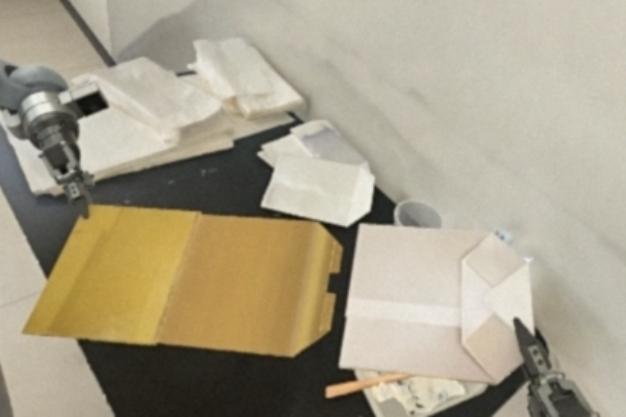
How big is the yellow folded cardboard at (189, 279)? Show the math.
Real size ≈ 34.7 cm
Opposite edges: (53, 268), (325, 291)
Size in the image = √((325 - 53)² + (291 - 268)²) = 273 px
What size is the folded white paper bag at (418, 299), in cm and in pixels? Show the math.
Real size ≈ 20.0 cm
Opposite edges: (349, 292), (533, 312)
Size in the image = √((533 - 349)² + (312 - 292)²) = 185 px
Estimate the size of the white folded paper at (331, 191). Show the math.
Real size ≈ 19.6 cm
Opposite edges: (272, 178), (371, 200)
Size in the image = √((371 - 272)² + (200 - 178)²) = 101 px
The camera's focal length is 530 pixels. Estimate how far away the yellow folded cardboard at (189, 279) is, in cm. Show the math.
Depth = focal length · real size / size in the image = 530 · 34.7 / 273 = 67.4 cm
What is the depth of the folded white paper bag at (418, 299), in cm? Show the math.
Depth = focal length · real size / size in the image = 530 · 20.0 / 185 = 57.3 cm
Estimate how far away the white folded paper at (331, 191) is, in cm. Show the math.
Depth = focal length · real size / size in the image = 530 · 19.6 / 101 = 102.9 cm
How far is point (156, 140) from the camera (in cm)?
105.8
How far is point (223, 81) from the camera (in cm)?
122.8
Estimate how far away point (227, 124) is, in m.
1.142
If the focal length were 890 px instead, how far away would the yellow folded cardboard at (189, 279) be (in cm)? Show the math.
Depth = focal length · real size / size in the image = 890 · 34.7 / 273 = 113.1 cm
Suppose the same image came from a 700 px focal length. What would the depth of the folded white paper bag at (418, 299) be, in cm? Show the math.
Depth = focal length · real size / size in the image = 700 · 20.0 / 185 = 75.7 cm
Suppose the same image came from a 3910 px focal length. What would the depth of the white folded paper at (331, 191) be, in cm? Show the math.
Depth = focal length · real size / size in the image = 3910 · 19.6 / 101 = 758.8 cm
